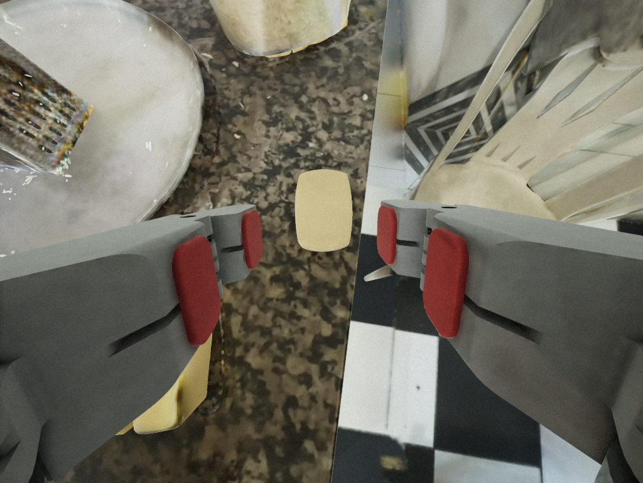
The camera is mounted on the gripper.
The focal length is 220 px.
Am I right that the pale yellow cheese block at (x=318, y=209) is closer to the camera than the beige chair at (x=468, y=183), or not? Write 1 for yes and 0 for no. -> 1
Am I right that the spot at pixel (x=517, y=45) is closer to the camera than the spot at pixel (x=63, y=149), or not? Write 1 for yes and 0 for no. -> 0
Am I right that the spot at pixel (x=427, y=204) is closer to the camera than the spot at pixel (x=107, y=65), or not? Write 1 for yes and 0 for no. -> 1
